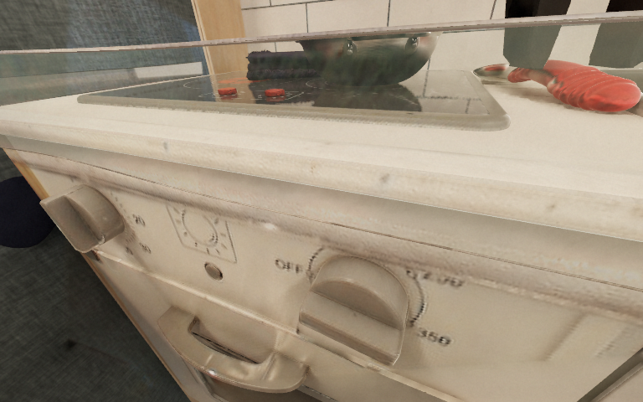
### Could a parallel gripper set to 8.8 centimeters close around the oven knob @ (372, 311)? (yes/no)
Yes.

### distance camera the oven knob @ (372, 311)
9.3 centimeters.

